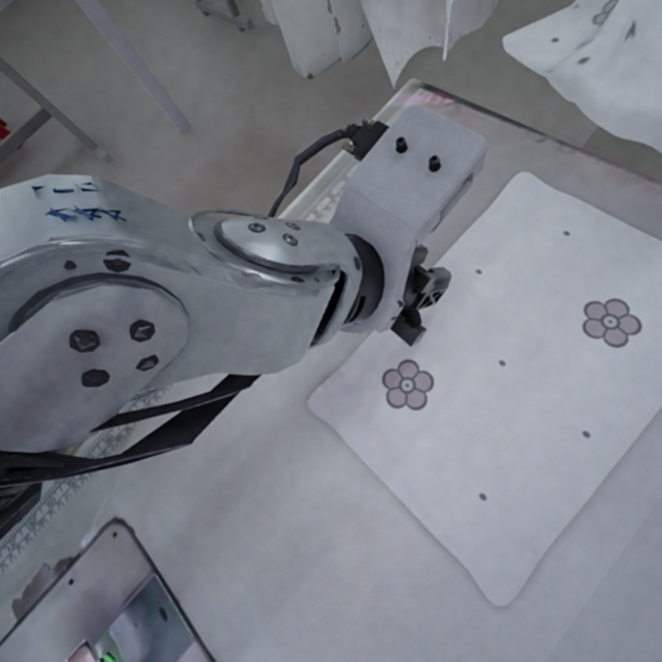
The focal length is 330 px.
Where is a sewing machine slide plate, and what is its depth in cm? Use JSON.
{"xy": [157, 634], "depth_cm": 26.4}
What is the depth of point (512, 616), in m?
0.223
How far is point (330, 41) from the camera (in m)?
0.955
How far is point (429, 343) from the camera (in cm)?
29.0
